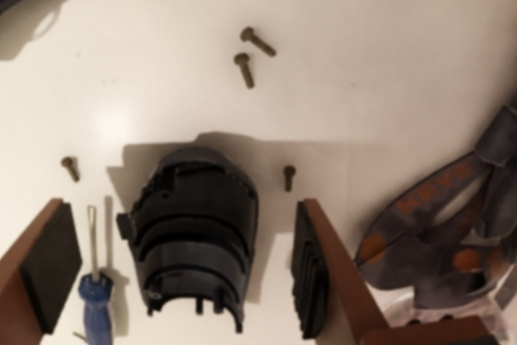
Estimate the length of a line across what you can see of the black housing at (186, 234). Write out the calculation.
True span ≈ 5.0 cm
Opposite edges: (116, 224), (255, 245)
Apparent span = √((255 - 116)² + (245 - 224)²) = 141 px
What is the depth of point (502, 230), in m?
0.150
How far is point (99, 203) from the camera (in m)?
0.158
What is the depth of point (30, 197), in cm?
15.7
